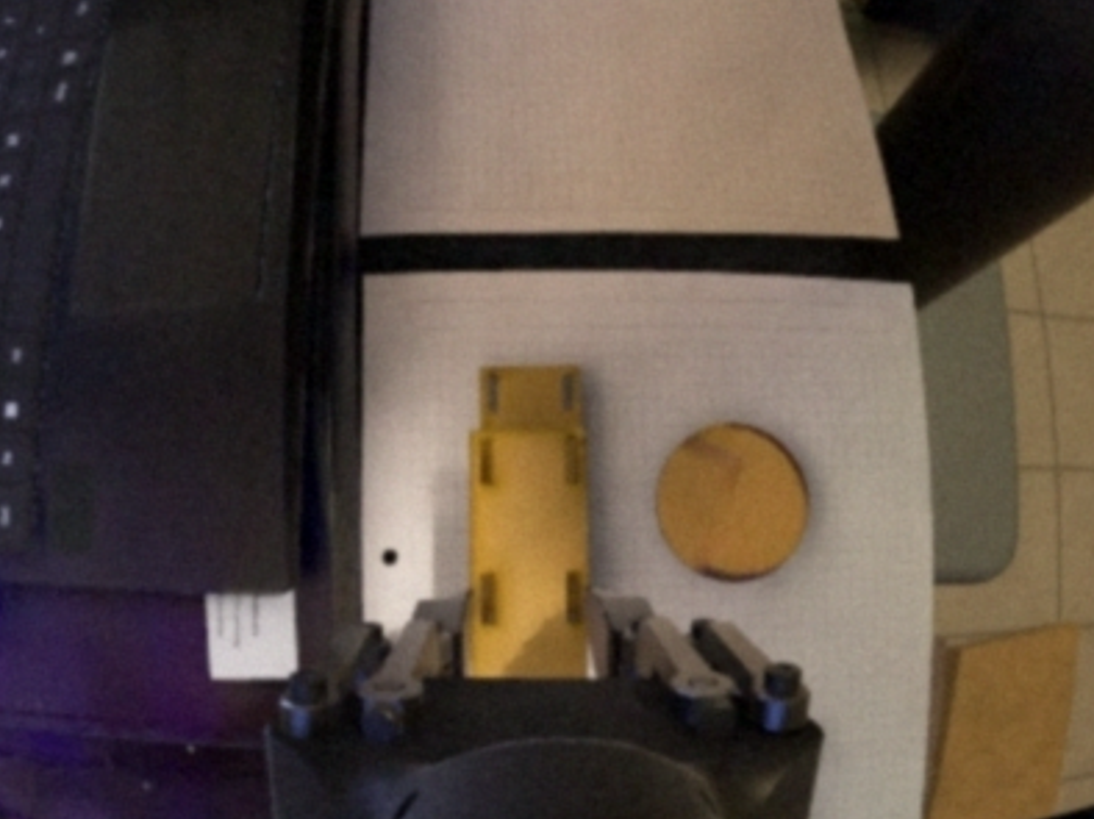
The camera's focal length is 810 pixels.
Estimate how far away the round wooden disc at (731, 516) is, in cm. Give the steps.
Physical span ≈ 5.6 cm
Opposite edges: (731, 421), (731, 582)
Span in pixels = 582 − 421 = 161 px
Distance = focal length × physical span ÷ span in pixels = 810 × 5.6 ÷ 161 = 28.2 cm
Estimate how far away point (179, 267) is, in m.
0.26
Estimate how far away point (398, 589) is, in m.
0.28
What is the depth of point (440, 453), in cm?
28.1
